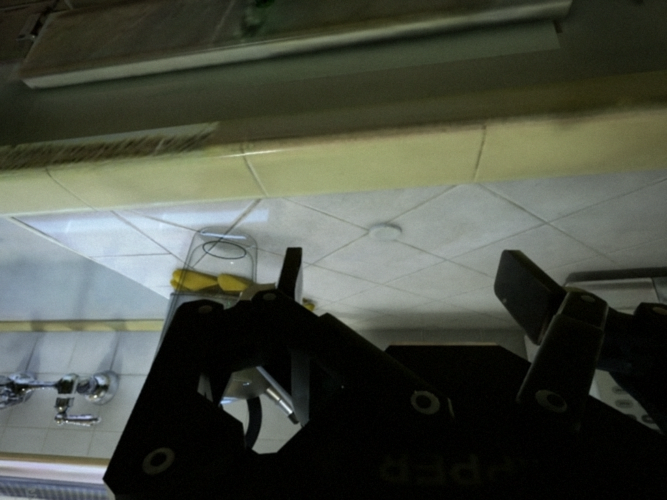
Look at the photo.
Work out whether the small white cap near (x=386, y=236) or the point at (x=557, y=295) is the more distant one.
small white cap near (x=386, y=236)

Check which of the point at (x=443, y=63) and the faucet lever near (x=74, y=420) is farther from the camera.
faucet lever near (x=74, y=420)

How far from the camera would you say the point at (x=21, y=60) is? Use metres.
0.367

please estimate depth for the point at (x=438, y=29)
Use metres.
0.275

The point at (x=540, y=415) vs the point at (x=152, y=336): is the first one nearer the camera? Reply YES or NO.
YES

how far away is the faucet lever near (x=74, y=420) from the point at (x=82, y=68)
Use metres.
0.654

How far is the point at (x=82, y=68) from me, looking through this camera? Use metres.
0.320

